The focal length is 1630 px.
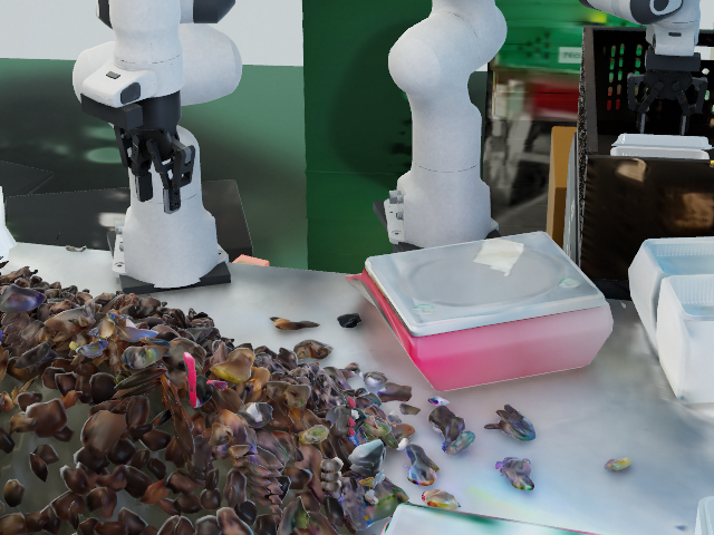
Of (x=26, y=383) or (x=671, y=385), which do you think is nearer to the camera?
(x=26, y=383)

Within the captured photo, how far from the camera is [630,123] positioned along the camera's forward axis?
10.026 ft

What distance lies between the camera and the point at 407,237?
8.757 ft

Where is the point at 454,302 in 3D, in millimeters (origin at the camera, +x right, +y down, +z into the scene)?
(138, 50, 2299)

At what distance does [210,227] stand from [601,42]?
875 millimetres

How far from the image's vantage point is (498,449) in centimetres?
216.8

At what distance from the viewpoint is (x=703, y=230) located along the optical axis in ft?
8.247

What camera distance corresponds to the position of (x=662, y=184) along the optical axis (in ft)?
8.154

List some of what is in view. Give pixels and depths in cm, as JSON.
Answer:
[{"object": "single mushroom", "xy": [243, 356], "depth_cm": 208.0}, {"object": "digital scale weighing pan", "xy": [466, 274], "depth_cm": 237.2}]

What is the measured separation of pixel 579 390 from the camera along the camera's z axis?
7.535 ft

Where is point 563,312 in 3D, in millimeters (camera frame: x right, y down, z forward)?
(293, 64, 2304)

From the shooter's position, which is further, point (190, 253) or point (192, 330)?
point (190, 253)

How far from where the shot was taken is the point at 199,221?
2542 mm

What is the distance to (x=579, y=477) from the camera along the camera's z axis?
2.112 metres

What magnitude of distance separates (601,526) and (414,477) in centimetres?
24.9

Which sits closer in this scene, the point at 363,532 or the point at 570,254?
the point at 363,532

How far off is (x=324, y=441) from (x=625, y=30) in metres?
1.236

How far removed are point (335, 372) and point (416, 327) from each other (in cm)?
14.9
